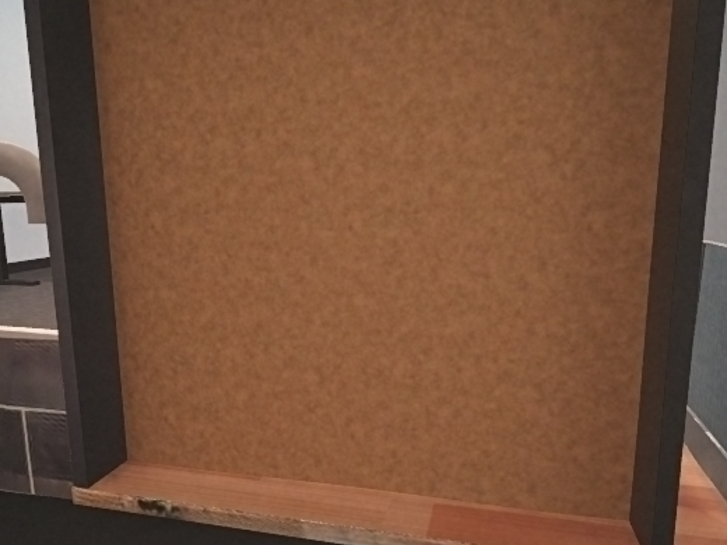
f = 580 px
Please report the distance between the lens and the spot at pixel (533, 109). about 300 mm
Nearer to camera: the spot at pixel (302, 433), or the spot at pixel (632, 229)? the spot at pixel (632, 229)
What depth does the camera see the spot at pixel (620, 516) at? about 320 mm
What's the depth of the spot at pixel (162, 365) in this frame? about 373 mm
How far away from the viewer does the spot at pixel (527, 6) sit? about 294 mm
